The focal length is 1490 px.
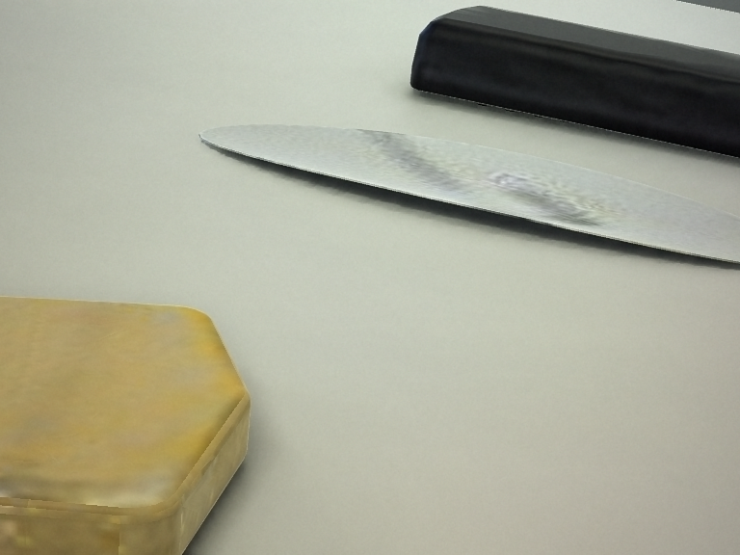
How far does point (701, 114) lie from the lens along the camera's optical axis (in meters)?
0.426

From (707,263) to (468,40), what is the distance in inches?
5.60

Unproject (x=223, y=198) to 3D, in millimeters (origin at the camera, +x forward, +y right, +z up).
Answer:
(342, -34, 18)

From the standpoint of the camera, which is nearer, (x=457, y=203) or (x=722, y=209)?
(x=457, y=203)

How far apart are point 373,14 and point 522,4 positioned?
91mm

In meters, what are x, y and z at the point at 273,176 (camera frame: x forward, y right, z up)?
(0.363, -0.024, 0.025)

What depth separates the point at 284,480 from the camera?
21.8 cm

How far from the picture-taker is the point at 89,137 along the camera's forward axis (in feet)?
1.245

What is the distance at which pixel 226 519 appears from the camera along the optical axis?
0.675 ft

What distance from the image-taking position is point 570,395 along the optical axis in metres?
0.258

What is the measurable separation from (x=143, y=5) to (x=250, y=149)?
0.646 ft

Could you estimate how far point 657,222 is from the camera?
0.358 meters

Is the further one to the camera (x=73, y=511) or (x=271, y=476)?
(x=271, y=476)

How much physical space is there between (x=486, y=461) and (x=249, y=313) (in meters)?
0.066

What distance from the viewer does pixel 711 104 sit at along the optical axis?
424mm

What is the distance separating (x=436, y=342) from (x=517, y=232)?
7.4 cm

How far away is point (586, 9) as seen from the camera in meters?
0.652

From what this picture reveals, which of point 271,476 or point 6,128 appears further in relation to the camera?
point 6,128

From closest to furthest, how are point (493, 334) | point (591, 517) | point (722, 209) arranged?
point (591, 517)
point (493, 334)
point (722, 209)

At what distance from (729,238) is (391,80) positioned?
6.22 inches

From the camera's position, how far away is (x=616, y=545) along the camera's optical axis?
21.0cm

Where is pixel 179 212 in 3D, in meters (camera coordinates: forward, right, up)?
(0.330, -0.042, 0.014)

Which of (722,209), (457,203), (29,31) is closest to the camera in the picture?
(457,203)
